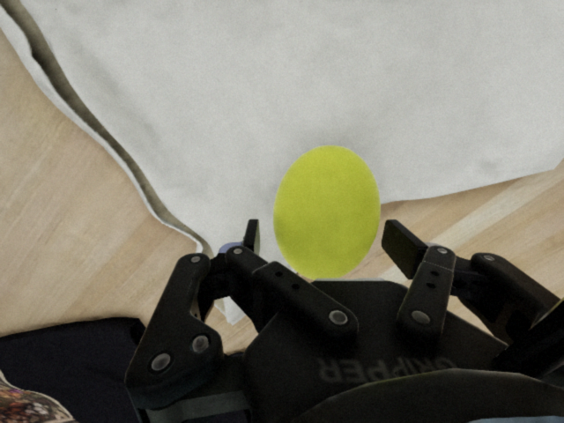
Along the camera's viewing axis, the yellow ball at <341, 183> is 11.9 centimeters out.
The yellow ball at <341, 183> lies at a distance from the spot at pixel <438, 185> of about 11.0 centimeters.
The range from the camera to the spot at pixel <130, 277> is 23.9 centimeters.
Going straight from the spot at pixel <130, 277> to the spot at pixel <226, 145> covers 17.6 centimeters.
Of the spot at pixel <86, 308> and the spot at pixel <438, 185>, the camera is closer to the spot at pixel <438, 185>.
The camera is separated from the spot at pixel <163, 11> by 14.7 centimeters.
